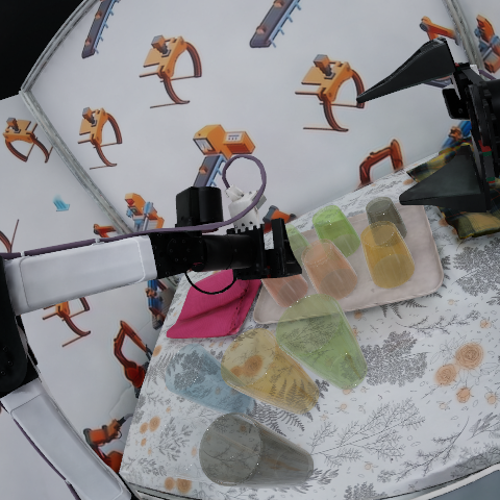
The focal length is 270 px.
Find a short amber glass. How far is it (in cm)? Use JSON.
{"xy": [389, 251], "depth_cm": 40.2}
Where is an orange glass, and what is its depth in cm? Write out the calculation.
Pixel: (330, 266)
Endpoints: (310, 243), (345, 296)
Span in the image = √((345 − 310)² + (296 − 243)²) = 64 px
True span ≈ 11.4 cm
Distance from the camera = focal length × true span / span in the image = 270 × 11.4 / 64 = 48.1 cm
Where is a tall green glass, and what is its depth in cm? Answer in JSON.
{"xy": [342, 366], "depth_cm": 29.9}
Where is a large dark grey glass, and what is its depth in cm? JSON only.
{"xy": [228, 448], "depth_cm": 26.1}
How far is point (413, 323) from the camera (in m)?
0.375
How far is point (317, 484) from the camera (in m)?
0.260
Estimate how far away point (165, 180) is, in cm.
75.4
